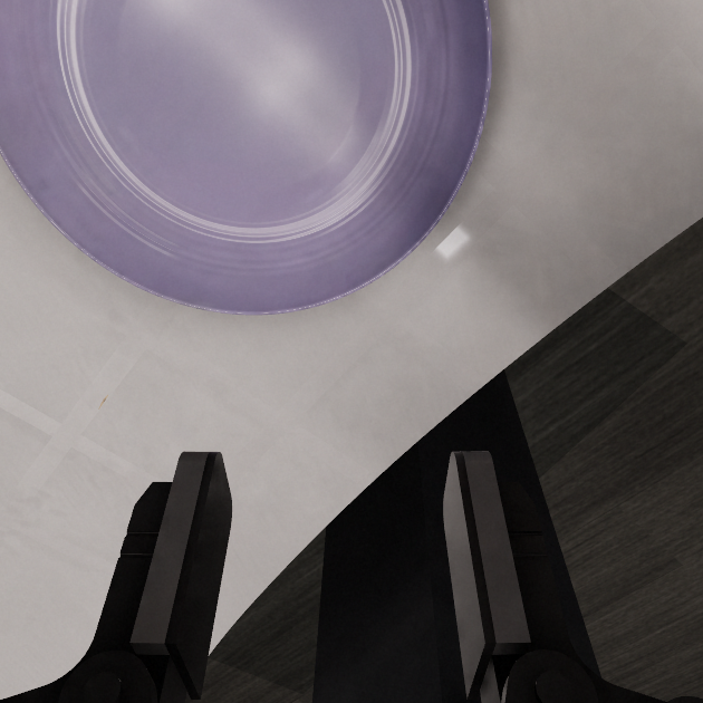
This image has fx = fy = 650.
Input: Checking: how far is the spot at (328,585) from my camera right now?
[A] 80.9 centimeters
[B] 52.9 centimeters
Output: [B]
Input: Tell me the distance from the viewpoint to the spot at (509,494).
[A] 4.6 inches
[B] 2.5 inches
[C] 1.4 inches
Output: [A]
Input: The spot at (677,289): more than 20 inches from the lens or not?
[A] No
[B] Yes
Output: [B]
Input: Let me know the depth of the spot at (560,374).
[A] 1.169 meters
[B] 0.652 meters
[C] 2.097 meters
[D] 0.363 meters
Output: [A]
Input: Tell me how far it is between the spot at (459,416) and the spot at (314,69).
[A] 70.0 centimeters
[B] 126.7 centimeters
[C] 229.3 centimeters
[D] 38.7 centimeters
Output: [D]
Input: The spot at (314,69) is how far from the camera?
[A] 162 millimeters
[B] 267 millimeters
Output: [B]
